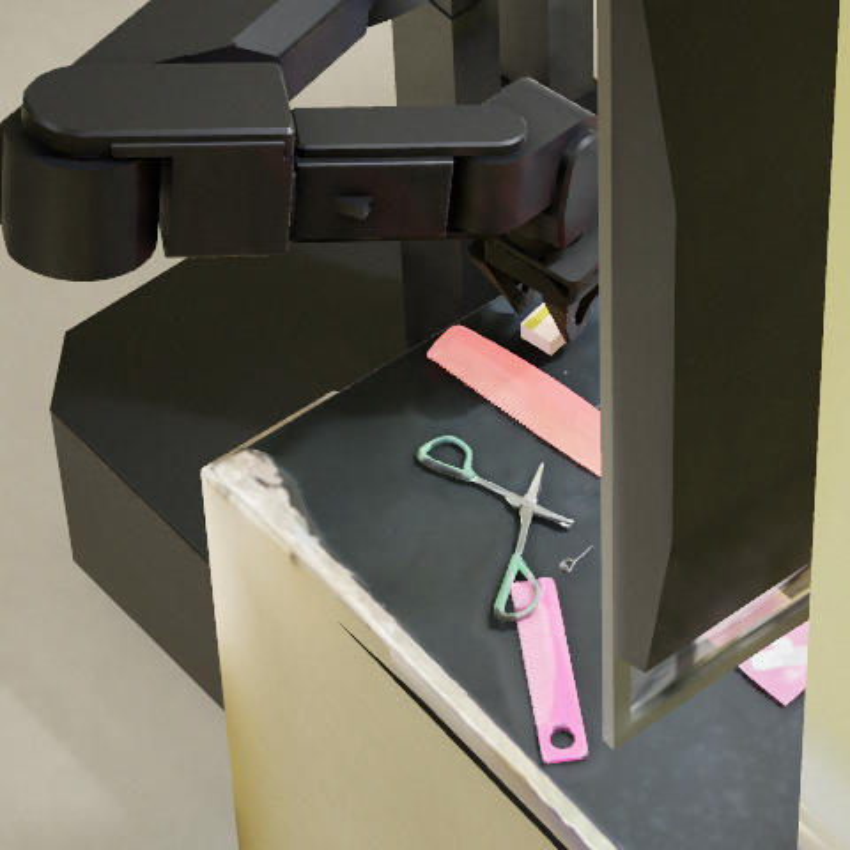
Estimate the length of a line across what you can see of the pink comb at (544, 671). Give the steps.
Physical size ≈ 2.9 cm
Edges: (528, 675), (571, 666)
Size in pixels = √((571 − 528)² + (675 − 666)²) = 44 px
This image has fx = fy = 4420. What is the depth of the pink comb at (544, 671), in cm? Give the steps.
Depth = focal length × physical size ÷ size in pixels = 4420 × 2.9 ÷ 44 = 291.3 cm
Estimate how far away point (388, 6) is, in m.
3.01
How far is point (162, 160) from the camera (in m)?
2.80
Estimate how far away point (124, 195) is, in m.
2.74
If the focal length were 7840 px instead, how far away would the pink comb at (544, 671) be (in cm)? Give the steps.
Depth = focal length × physical size ÷ size in pixels = 7840 × 2.9 ÷ 44 = 516.7 cm
